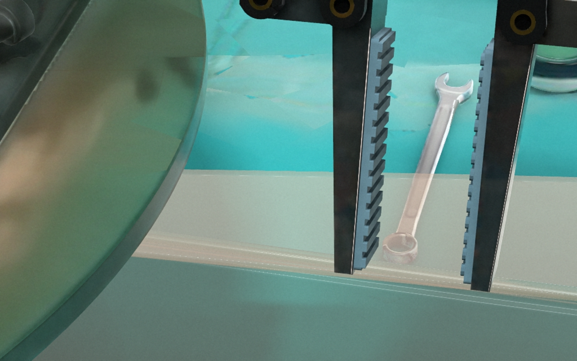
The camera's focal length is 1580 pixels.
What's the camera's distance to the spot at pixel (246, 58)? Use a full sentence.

The scene depth at the spot at pixel (246, 58) is 29.6 in.

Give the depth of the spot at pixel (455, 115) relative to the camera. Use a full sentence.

From the viewpoint of this photo, the spot at pixel (455, 115) is 27.8 in away.

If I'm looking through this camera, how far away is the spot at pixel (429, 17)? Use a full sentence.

The z-distance from the camera to the spot at pixel (429, 17) is 30.6 in.

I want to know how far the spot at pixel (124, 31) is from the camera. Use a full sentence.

The spot at pixel (124, 31) is at a depth of 20.3 in.

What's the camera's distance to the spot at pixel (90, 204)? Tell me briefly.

The depth of the spot at pixel (90, 204) is 17.3 in.

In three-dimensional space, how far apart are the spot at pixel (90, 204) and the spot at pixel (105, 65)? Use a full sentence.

Taking depth into account, the spot at pixel (90, 204) and the spot at pixel (105, 65) are 2.9 in apart.

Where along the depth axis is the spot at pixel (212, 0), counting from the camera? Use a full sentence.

The distance between the lens and the spot at pixel (212, 0) is 31.4 in.

